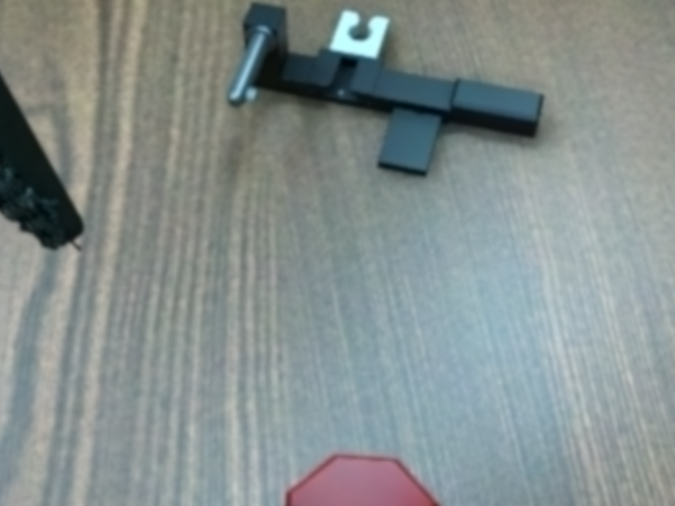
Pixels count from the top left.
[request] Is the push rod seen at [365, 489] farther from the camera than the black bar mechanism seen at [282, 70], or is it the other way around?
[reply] That would be the black bar mechanism.
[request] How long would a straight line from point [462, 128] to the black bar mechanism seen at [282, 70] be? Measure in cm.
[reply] Best guess: 10.2 centimetres.
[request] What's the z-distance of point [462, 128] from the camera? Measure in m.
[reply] The depth is 0.581 metres.
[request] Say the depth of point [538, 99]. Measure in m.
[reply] 0.568 metres or so.
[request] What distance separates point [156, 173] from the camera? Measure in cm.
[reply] About 56.5 centimetres.
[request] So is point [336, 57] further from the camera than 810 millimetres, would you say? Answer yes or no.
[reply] no
